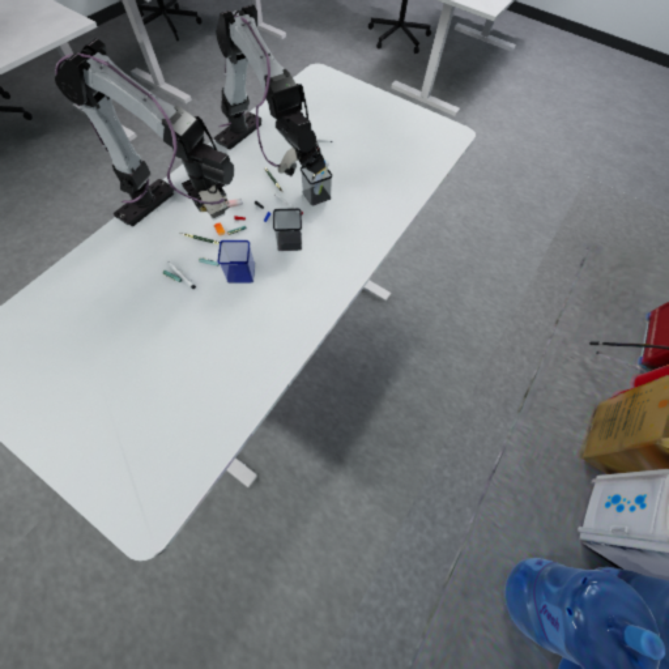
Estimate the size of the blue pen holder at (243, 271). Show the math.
Real size ≈ 12.4 cm
Edge pixels: (235, 240), (235, 283)
Size in pixels = 283 - 240 = 43 px
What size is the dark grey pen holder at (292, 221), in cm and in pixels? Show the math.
Real size ≈ 12.5 cm
Edge pixels: (287, 208), (287, 250)
Size in pixels = 250 - 208 = 42 px
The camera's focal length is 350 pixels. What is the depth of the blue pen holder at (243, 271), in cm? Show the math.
Depth = focal length * real size / size in pixels = 350 * 12.4 / 43 = 100.9 cm
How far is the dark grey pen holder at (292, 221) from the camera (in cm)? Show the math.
Depth = focal length * real size / size in pixels = 350 * 12.5 / 42 = 104.2 cm
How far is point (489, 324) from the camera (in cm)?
217.5
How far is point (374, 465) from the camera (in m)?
1.792
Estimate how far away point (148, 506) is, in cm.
78.9
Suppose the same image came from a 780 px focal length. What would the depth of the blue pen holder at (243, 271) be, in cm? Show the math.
Depth = focal length * real size / size in pixels = 780 * 12.4 / 43 = 224.9 cm
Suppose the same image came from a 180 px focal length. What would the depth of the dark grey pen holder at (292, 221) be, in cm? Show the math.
Depth = focal length * real size / size in pixels = 180 * 12.5 / 42 = 53.6 cm
